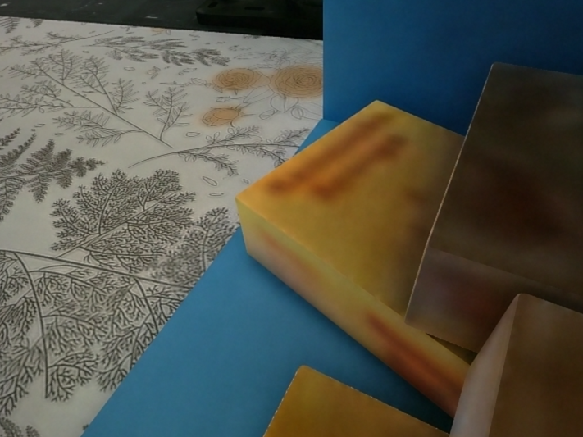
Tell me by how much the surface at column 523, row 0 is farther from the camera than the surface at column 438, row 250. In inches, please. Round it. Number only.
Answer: 2
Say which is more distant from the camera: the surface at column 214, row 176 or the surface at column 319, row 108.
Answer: surface at column 319, row 108
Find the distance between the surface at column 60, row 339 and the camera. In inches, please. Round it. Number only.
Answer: 5
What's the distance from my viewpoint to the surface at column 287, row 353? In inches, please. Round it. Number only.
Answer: 4
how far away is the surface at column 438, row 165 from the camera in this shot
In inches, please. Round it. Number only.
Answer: 5
